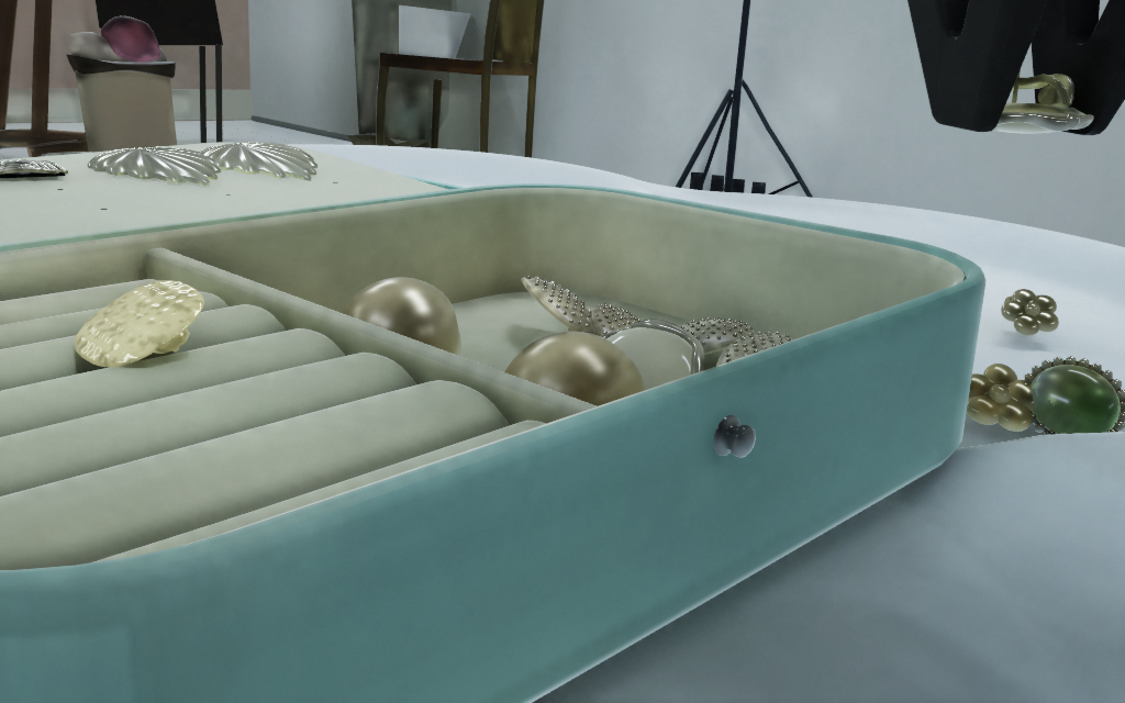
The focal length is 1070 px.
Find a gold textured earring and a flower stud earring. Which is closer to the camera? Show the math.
Gold textured earring: pixel (151, 315), depth ≈ 12.5 cm
Flower stud earring: pixel (1022, 304), depth ≈ 23.1 cm
Compare the depths: 12.5 < 23.1
Closer to the camera: gold textured earring
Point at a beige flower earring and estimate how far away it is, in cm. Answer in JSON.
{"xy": [1002, 388], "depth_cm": 18.2}
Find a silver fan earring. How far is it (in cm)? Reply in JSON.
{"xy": [299, 164], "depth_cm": 26.6}
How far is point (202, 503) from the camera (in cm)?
9.1
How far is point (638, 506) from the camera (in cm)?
10.6
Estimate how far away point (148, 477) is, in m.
0.09
